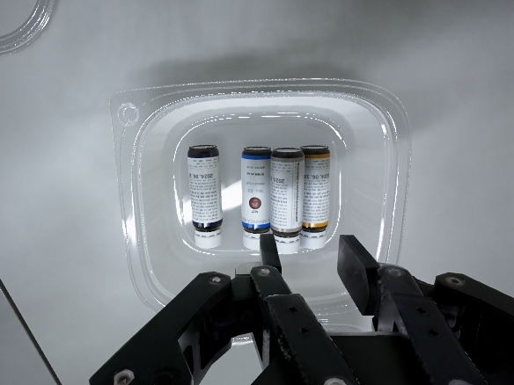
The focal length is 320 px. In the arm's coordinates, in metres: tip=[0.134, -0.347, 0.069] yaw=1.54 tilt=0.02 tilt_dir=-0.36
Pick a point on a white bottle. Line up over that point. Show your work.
White bottle: pixel (260, 192)
Where the gripper would land: (288, 208)
Offset right in the image ≈ -0.019 m
Offset up in the image ≈ 0.010 m
Image right, in the arm's axes = (cos(yaw), sin(yaw)) = (cos(1.54), sin(1.54)) = (0.031, 1.000)
Image up, in the arm's axes = (-sin(yaw), cos(yaw)) = (-1.000, 0.031)
Move = offset right × image right + offset up × image up = -0.019 × (0.031, 1.000) + 0.010 × (-1.000, 0.031) = (-0.011, -0.019) m
New position = tip + move = (0.134, -0.347) + (-0.011, -0.019) = (0.123, -0.366) m
Length of the move = √((-0.011)² + (-0.019)²) = 0.022 m
Lined up already (within 0.02 m)? 0.022 ≥ 0.02, so no
